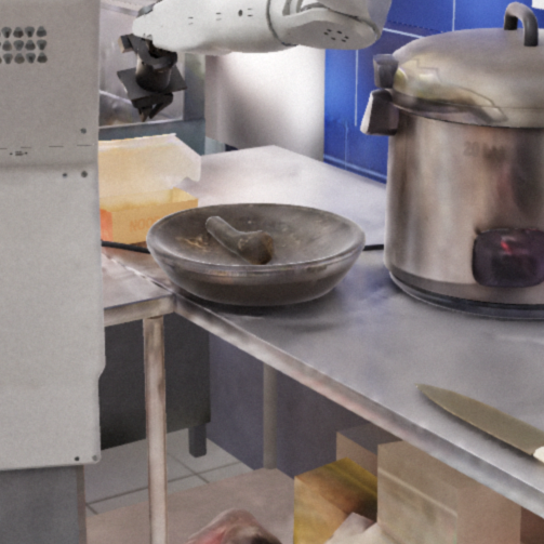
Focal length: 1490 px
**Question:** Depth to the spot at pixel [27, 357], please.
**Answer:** ~182 centimetres

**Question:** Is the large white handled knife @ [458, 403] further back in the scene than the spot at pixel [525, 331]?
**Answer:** no

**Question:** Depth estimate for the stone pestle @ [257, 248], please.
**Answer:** ~238 centimetres

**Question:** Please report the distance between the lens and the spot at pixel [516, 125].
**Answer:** ~215 centimetres

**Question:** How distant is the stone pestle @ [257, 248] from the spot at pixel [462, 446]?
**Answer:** ~66 centimetres

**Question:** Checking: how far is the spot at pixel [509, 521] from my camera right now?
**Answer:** ~219 centimetres

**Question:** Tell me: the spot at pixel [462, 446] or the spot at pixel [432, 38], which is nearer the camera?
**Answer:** the spot at pixel [462, 446]

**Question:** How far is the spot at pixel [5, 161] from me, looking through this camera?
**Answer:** ~173 centimetres

